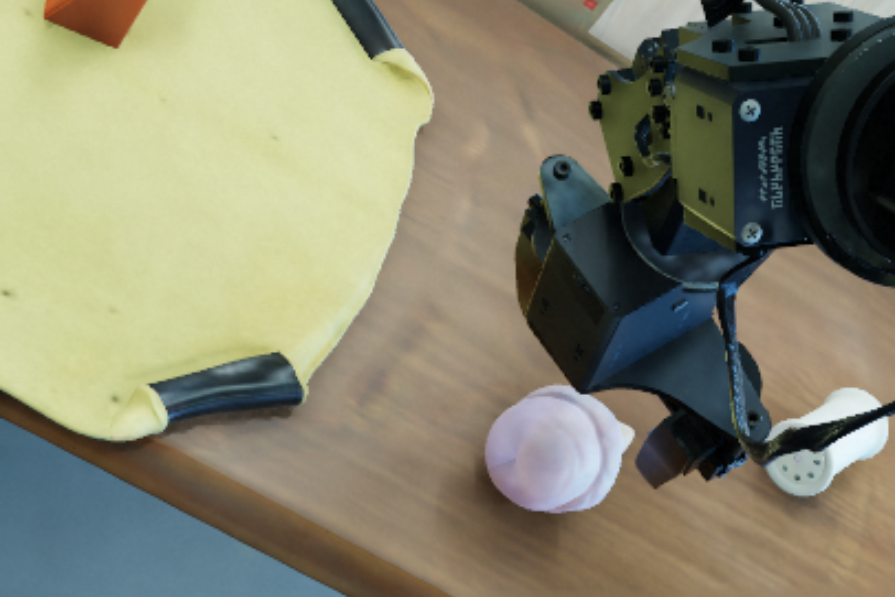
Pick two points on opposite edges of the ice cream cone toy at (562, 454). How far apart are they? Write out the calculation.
Physical size: about 4.5 cm
Edge pixels: (496, 421), (614, 480)
Size in the image = sqrt((614 - 496)^2 + (480 - 421)^2) = 132 px
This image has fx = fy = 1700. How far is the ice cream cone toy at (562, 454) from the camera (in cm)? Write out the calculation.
Depth = focal length * physical size / size in the image = 1700 * 4.5 / 132 = 58.0 cm
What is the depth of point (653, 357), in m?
0.46
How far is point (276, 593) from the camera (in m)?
1.06
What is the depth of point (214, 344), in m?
0.52
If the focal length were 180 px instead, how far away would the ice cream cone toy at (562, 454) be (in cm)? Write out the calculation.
Depth = focal length * physical size / size in the image = 180 * 4.5 / 132 = 6.1 cm
